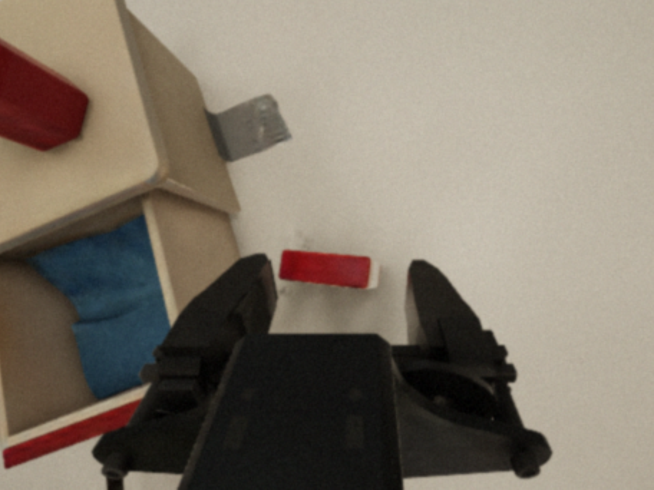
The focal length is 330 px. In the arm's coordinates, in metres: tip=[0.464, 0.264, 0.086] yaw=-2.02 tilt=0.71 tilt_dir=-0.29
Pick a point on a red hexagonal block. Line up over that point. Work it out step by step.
Red hexagonal block: at (15, 93)
Spot straight below the gripper: (356, 279)
Error right in the image ≈ -0.141 m
Error up in the image ≈ 0.081 m
Image right, in the arm's axes = (cos(yaw), sin(yaw)) = (cos(-2.02), sin(-2.02)) = (-0.434, -0.901)
Image up, in the arm's axes = (-sin(yaw), cos(yaw)) = (0.901, -0.434)
Move = error right * image right + error up * image up = -0.141 * (-0.434, -0.901) + 0.081 * (0.901, -0.434) = (0.134, 0.092) m
Target = tip + move = (0.464, 0.264) + (0.134, 0.092) = (0.598, 0.356) m
Length of the move = sqrt(0.134^2 + 0.092^2) = 0.163 m
Lined up to begin with (within 0.02 m)? 0.163 >= 0.02, so no
